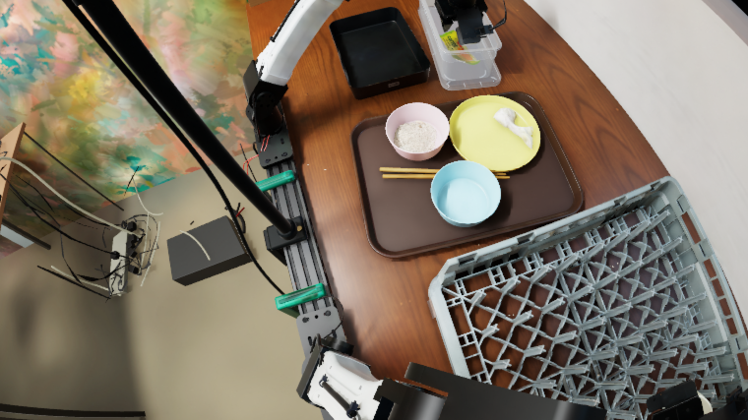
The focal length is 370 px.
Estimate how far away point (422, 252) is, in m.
0.60
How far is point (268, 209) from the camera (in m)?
0.53
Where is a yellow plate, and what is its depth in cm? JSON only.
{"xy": [475, 147], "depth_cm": 69.4}
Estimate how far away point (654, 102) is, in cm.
60.0
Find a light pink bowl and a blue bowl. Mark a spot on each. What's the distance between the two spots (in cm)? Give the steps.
Light pink bowl: at (400, 117), depth ≈ 71.8 cm
Blue bowl: at (467, 187), depth ≈ 65.7 cm
Gap across the image ≈ 18.3 cm
Depth gap = 71.8 − 65.7 = 6.1 cm
Distance = √(gap across the image² + depth gap²) = √(18.3² + 6.1²) = 19.3 cm
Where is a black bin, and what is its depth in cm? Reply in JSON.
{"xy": [391, 62], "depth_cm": 83.5}
